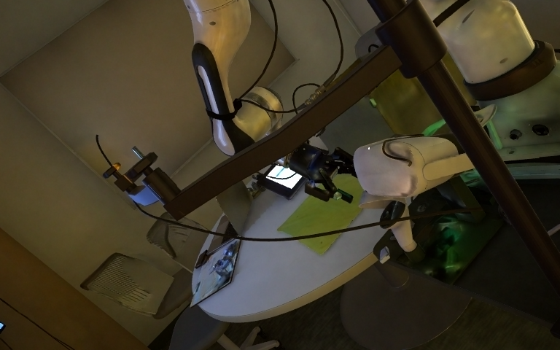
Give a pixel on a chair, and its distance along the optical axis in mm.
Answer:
(118, 288), 2265 mm

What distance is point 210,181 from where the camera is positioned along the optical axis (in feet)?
1.149

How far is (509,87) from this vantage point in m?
0.574

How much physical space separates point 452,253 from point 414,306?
1.117 m

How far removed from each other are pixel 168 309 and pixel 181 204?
2131mm

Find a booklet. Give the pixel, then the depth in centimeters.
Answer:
[212, 268], 148.1 centimeters

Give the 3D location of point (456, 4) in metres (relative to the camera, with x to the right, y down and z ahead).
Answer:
(0.284, -0.276, 0.589)

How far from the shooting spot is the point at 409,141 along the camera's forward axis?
54.8 centimetres

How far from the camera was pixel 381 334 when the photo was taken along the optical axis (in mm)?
1609

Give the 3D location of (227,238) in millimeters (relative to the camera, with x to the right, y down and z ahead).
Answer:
(-231, 283, 1617)

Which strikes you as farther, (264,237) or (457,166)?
(264,237)

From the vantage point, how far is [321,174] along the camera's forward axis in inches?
32.36

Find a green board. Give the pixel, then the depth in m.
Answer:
(464, 238), 0.626 m

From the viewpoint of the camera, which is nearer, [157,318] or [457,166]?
[457,166]

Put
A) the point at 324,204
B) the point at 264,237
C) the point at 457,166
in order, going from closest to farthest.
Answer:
1. the point at 457,166
2. the point at 324,204
3. the point at 264,237

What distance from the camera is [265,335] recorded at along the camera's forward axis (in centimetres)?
211.3

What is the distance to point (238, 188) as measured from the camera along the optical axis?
1.729 metres

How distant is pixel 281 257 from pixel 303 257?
0.115 metres

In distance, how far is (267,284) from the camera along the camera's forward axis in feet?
3.678

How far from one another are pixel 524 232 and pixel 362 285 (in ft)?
5.467
